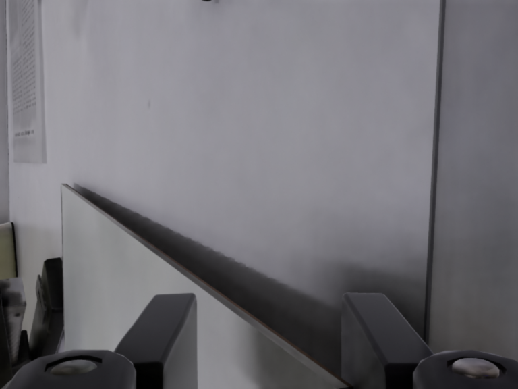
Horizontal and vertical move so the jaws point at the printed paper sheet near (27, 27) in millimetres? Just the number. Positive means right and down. (-178, -123)
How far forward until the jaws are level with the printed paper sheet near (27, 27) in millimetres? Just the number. 374
